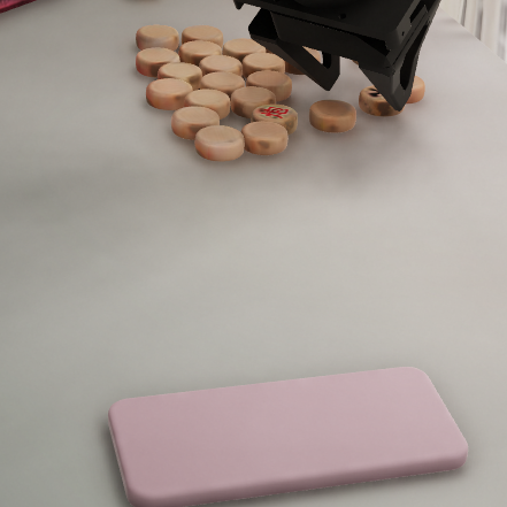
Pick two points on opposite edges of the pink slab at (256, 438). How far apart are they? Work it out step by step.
Physical span ≈ 13.4 cm
Opposite edges: (117, 457), (449, 413)
Apparent span = √((449 - 117)² + (457 - 413)²) = 335 px
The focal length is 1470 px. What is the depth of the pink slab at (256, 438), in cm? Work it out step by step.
Depth = focal length · physical span / apparent span = 1470 · 13.4 / 335 = 58.8 cm
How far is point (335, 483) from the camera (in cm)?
56.2
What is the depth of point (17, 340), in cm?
63.9
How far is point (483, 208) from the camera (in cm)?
77.4
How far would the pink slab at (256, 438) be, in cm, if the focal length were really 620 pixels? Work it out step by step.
Depth = focal length · physical span / apparent span = 620 · 13.4 / 335 = 24.8 cm
